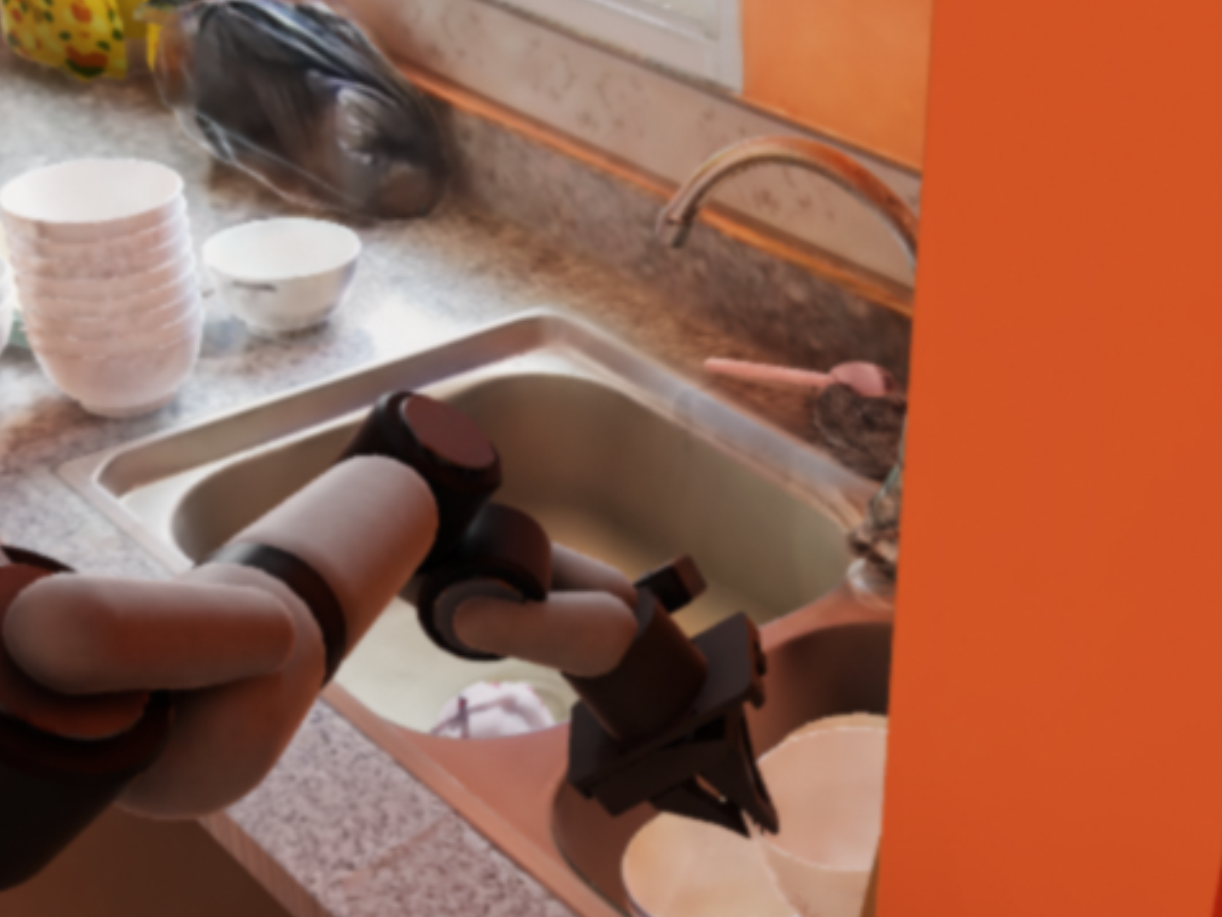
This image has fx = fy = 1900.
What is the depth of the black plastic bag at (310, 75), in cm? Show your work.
True size ~ 16.4 cm
Opposite edges: (240, 166), (351, 23)
Size in the image = sqrt((351 - 240)**2 + (166 - 23)**2) = 181 px
Depth = focal length * true size / size in the image = 1900 * 16.4 / 181 = 172.2 cm
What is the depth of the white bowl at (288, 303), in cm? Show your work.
True size ~ 10.4 cm
Opposite edges: (210, 279), (352, 279)
Size in the image = 352 - 210 = 142 px
Depth = focal length * true size / size in the image = 1900 * 10.4 / 142 = 139.2 cm
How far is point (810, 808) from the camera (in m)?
0.999
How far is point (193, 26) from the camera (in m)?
1.700
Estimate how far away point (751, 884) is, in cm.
114.5
